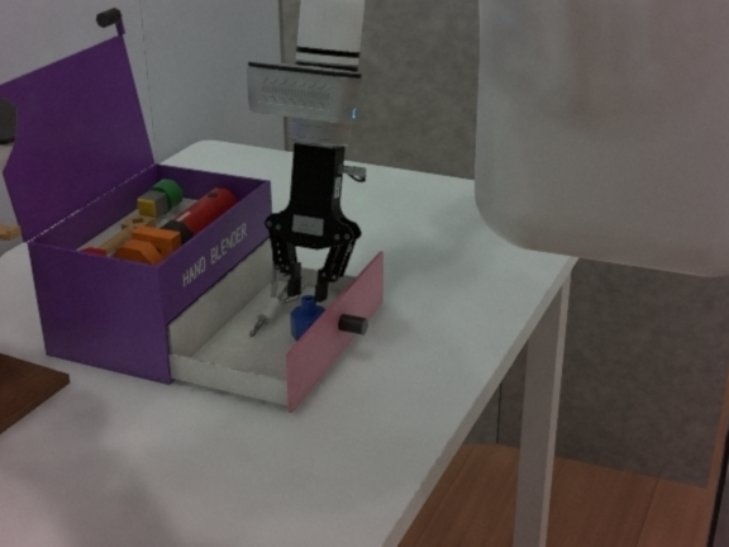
Q1. Report the depth value at the point at 241,193.
A1. Approximately 108 cm

Q2. Could you figure out which of the point at 275,467 and the whisk near 271,305 is farther away?
A2. The whisk near 271,305

Q3. Give me the depth of the point at 472,467.
A3. Approximately 203 cm

Q4. Checking: how far is the point at 12,356 from my camera right now?
A4. Approximately 97 cm

Q5. Give me the difference in range between the point at 396,456 and the point at 675,108, the first being farther.
A5. Approximately 27 cm

Q6. Report the point-to-point distance between the point at 275,467 and the whisk near 271,305.
A6. Approximately 23 cm

Q7. From where this photo was taken, how far away is the point at 565,266?
A7. Approximately 117 cm

